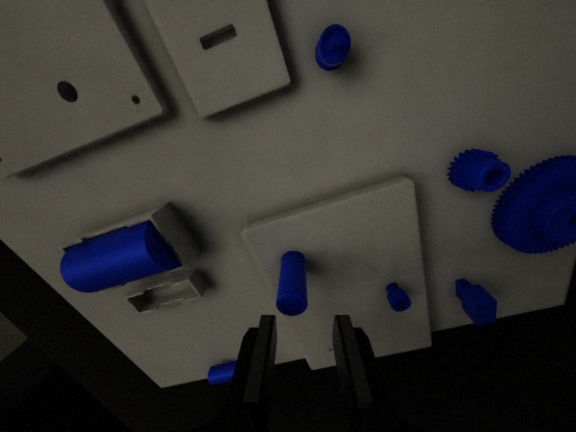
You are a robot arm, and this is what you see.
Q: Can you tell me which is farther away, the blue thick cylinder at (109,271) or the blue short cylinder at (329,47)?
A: The blue thick cylinder
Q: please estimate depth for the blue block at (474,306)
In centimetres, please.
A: 13.9 cm
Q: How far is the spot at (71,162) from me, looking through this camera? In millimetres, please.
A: 136 mm
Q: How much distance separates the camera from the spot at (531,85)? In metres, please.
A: 0.105 m
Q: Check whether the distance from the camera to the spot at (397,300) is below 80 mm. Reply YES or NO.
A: NO
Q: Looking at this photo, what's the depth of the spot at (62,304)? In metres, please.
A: 0.199 m
